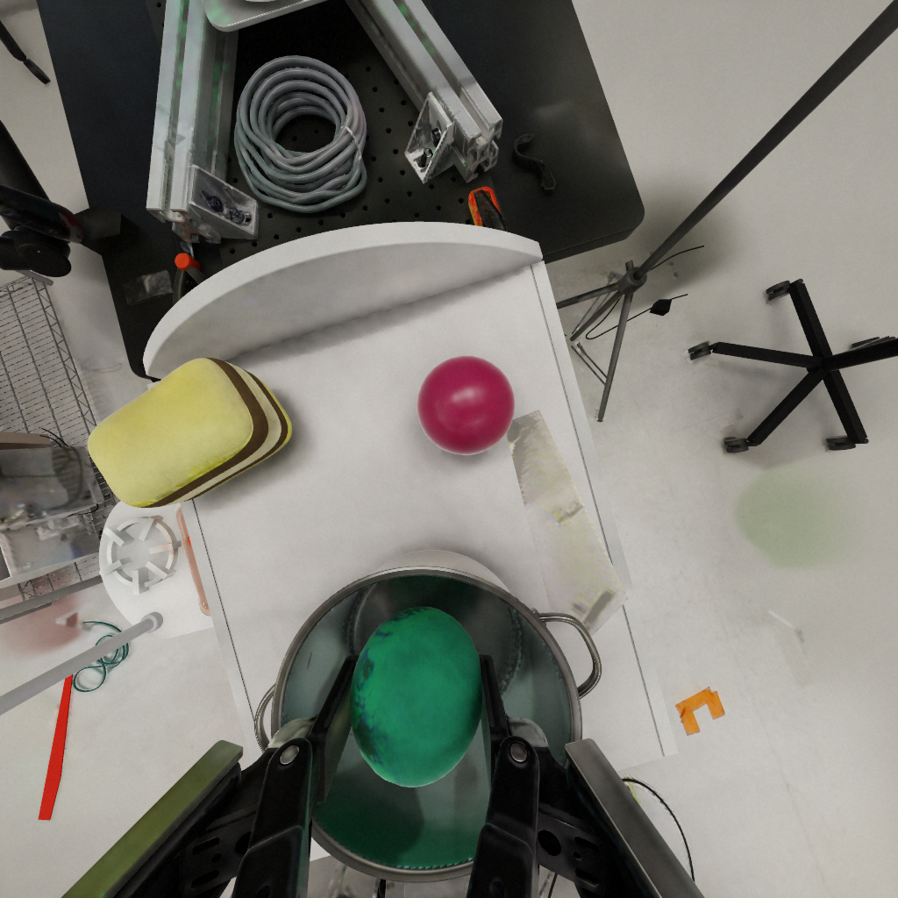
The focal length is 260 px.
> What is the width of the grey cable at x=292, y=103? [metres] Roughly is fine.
0.14 m
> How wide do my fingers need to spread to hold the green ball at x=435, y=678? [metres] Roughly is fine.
0.05 m
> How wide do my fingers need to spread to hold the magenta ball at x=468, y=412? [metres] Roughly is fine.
0.05 m
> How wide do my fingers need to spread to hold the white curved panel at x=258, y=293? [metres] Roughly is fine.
0.05 m
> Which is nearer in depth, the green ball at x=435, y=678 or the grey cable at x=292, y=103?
The green ball
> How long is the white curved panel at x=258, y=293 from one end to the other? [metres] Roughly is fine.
0.18 m
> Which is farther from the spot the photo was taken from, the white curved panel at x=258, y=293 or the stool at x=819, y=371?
The stool
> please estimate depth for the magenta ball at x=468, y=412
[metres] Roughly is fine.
0.11 m
